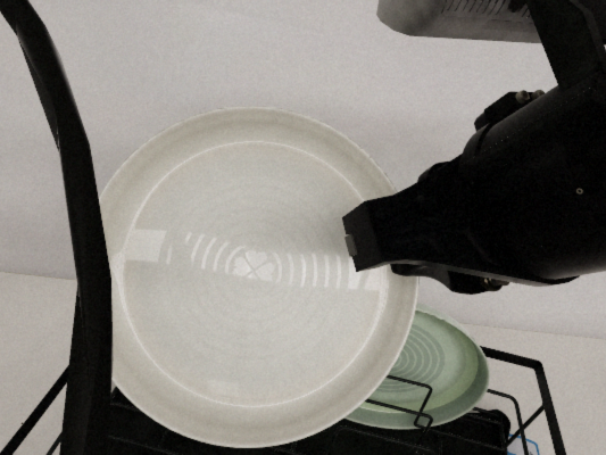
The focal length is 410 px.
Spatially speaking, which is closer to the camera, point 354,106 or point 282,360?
point 282,360

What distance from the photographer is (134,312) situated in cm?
23.9

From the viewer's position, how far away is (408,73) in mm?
366

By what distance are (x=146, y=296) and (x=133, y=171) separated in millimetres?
72

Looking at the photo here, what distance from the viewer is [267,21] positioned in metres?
0.34

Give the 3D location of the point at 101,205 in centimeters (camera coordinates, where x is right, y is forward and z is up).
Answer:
(-11.0, 22.7, 1.2)

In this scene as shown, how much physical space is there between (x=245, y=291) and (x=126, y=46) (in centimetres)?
25.7

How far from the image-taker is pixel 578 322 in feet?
1.88

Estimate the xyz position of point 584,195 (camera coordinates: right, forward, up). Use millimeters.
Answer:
(75, 109, 9)

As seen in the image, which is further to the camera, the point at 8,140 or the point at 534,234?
the point at 8,140

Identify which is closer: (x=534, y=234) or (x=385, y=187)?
(x=534, y=234)

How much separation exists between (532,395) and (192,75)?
20.93 inches

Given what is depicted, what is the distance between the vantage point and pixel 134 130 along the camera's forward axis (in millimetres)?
409

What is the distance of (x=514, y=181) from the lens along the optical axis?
128 millimetres

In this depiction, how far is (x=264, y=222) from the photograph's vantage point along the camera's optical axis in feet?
0.80

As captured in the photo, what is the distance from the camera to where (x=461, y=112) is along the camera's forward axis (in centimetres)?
38.7

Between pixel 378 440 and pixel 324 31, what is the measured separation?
15.70 inches

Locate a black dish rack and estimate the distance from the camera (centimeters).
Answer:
(534,365), 39.1 centimeters
